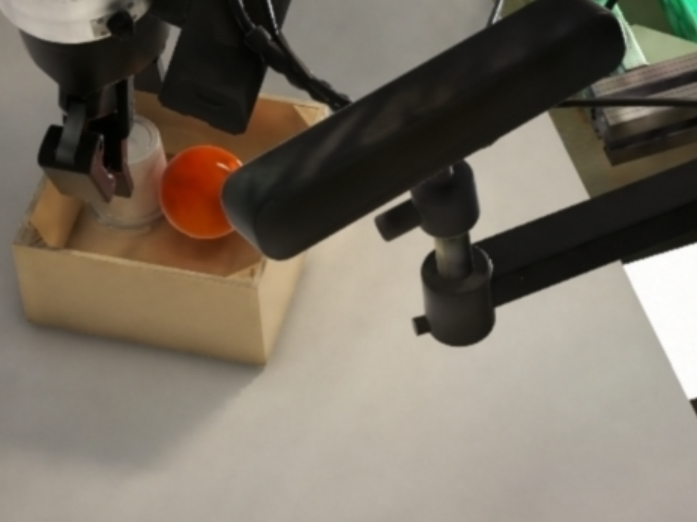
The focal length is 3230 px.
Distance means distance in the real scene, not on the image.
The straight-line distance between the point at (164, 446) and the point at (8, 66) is 0.29 m.
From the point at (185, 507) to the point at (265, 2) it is 0.27 m.
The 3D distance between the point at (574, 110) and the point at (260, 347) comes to 0.37 m.
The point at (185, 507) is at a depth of 1.61 m.
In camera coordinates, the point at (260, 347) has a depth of 1.66 m.
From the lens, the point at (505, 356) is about 1.67 m away.
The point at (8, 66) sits 1.82 m from the camera.
